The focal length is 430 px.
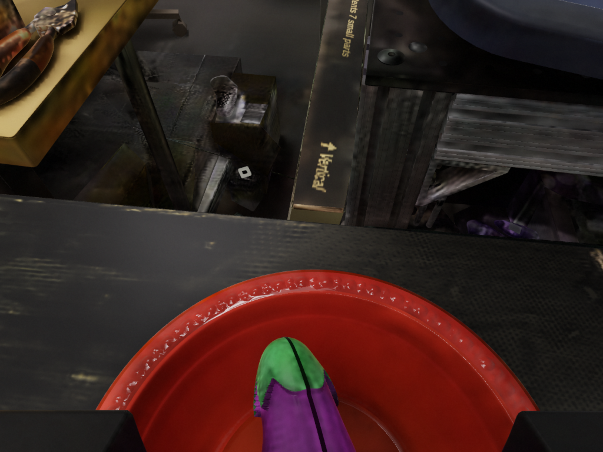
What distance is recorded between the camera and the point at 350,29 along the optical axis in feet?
1.762

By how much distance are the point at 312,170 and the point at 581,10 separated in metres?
0.249

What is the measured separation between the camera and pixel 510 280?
24.6 centimetres

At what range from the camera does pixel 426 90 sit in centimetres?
24.6

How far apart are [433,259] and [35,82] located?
31.5 cm

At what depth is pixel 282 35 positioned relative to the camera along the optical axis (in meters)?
1.771

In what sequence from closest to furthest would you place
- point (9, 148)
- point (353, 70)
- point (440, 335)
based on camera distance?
point (440, 335), point (9, 148), point (353, 70)

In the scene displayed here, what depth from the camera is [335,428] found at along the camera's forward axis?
133 millimetres

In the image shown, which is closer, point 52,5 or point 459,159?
point 459,159

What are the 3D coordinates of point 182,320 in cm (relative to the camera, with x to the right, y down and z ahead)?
(-5.0, 4.0, 17.9)

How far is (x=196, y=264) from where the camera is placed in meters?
0.255

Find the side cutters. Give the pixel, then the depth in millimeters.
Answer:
(50, 28), 345 millimeters

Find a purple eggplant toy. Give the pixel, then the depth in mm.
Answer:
(285, 369), 143 mm

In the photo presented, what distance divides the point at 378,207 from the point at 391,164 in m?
0.048

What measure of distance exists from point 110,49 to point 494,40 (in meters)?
0.332

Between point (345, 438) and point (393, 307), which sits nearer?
point (345, 438)

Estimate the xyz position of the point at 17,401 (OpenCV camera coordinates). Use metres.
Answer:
(-0.140, 0.087, 0.210)

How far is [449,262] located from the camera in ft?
0.833

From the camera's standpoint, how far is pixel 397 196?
32.6 centimetres
